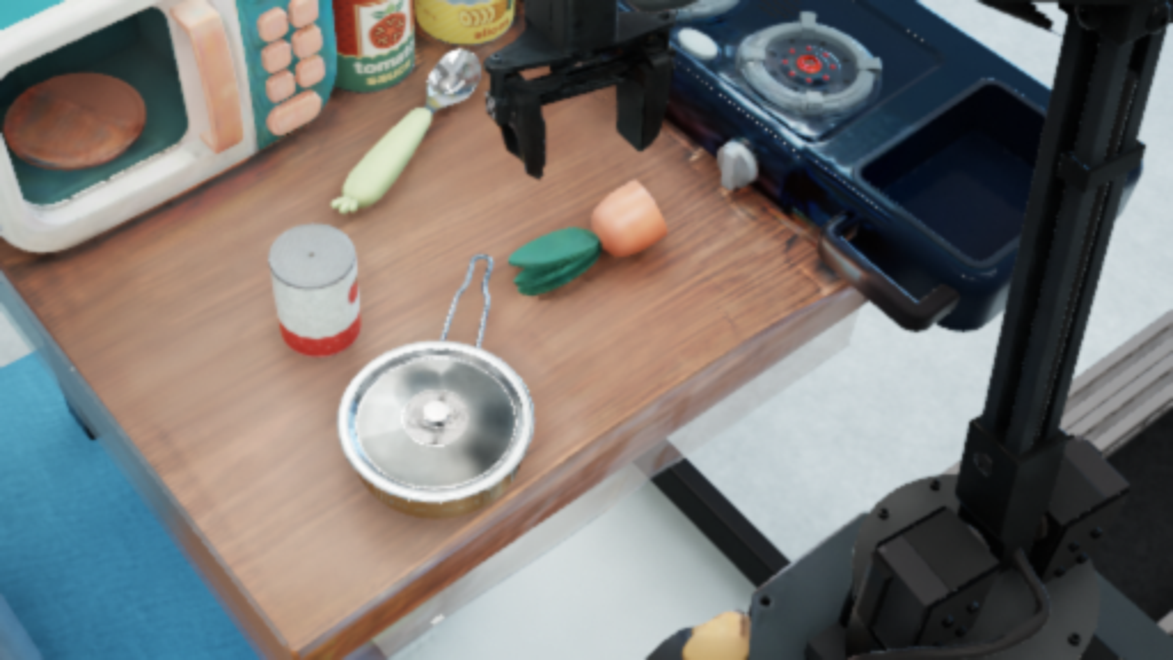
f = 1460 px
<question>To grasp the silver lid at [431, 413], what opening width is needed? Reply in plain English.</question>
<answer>A gripper closing on the silver lid at [431, 413] needs an opening of about 98 millimetres.</answer>
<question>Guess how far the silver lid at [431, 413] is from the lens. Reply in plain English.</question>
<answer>The camera depth at the silver lid at [431, 413] is 729 millimetres.</answer>
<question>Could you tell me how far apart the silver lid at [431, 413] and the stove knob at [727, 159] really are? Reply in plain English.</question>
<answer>The silver lid at [431, 413] and the stove knob at [727, 159] are 259 millimetres apart.</answer>
